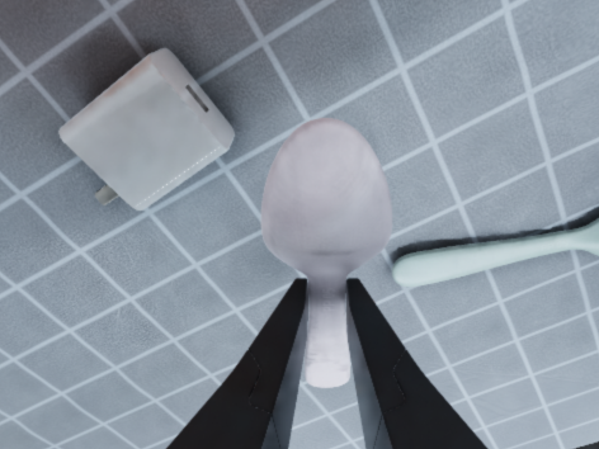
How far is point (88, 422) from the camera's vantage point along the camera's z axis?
0.962ft

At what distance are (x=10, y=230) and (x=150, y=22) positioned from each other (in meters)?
0.134

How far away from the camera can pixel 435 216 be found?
206 millimetres

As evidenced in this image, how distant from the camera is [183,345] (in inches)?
10.04

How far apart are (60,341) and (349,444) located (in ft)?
0.718

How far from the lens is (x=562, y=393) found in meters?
0.275

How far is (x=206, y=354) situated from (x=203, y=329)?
0.022 meters

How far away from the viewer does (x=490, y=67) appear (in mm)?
169

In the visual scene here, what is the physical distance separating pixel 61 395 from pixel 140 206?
0.187 m

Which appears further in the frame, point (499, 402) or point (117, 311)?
point (499, 402)

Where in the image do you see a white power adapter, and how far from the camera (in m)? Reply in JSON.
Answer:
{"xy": [132, 127], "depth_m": 0.158}

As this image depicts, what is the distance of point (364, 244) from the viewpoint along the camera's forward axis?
3.77 inches

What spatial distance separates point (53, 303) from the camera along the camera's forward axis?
0.784ft

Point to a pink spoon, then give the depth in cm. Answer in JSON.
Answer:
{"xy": [344, 206], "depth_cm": 8.7}

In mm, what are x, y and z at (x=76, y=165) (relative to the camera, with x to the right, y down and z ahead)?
(-107, -29, 198)

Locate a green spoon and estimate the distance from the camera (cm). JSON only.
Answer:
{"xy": [452, 263], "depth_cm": 21.2}

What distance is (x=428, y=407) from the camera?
0.260 feet

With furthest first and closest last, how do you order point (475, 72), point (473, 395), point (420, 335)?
point (473, 395)
point (420, 335)
point (475, 72)

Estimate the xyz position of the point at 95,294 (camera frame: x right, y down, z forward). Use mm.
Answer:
(-117, 41, 235)

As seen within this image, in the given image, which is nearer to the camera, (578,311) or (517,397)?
(578,311)
